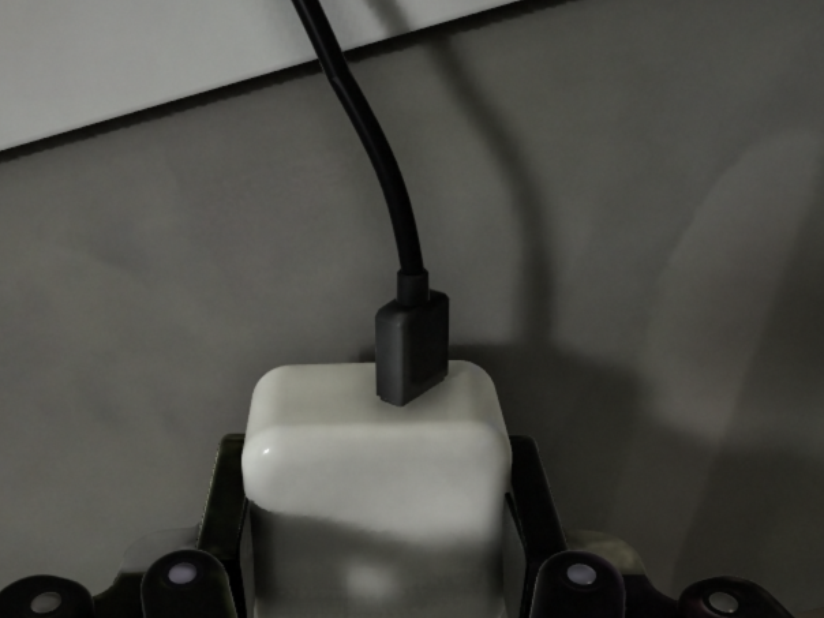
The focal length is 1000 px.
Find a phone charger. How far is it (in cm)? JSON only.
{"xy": [411, 564], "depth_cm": 17.0}
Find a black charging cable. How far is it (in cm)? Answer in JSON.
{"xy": [388, 173], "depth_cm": 15.5}
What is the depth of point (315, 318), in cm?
20.1
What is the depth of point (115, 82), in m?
0.173
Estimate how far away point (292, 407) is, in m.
0.167
